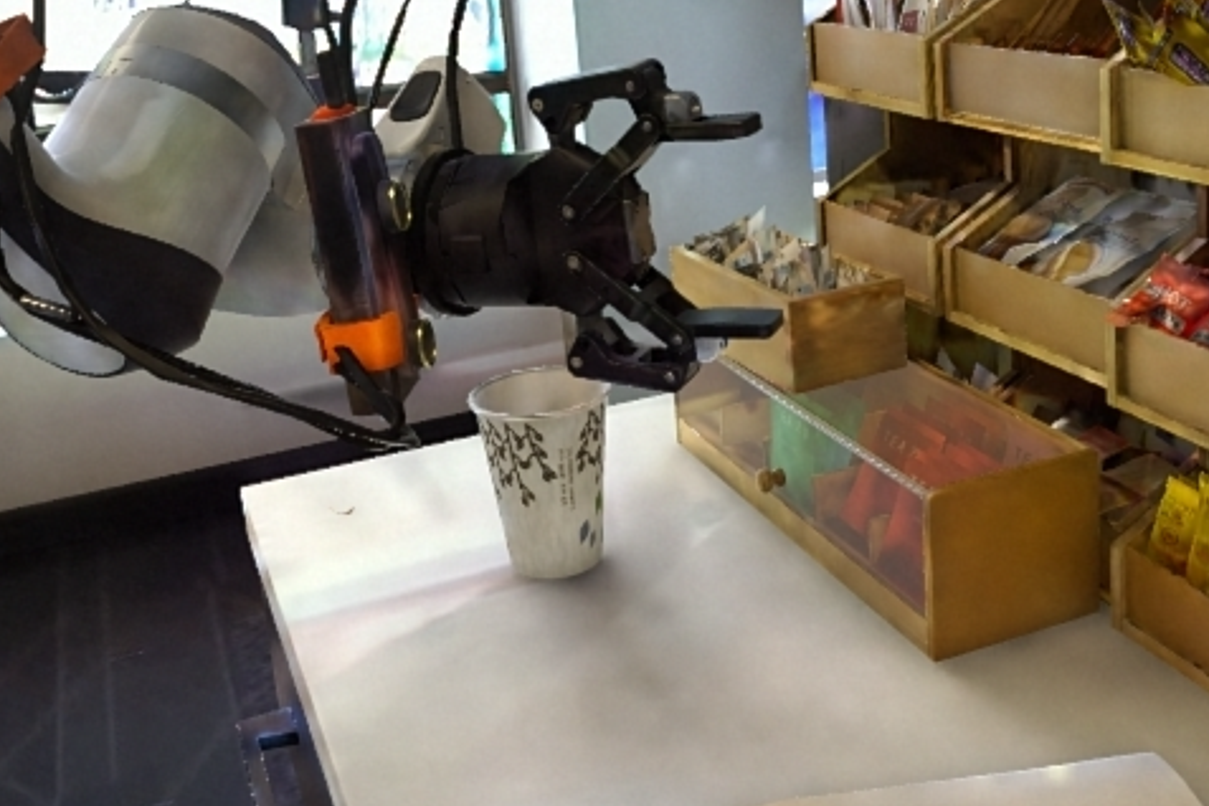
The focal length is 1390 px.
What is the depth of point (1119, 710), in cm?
68.3
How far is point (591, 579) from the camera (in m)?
0.858
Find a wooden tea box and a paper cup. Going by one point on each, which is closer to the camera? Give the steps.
Wooden tea box: pixel (921, 558), depth: about 73.3 cm
Paper cup: pixel (556, 520), depth: about 84.7 cm
Compare the depths: 73.3 < 84.7
Closer to the camera: wooden tea box
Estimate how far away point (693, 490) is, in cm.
97.4
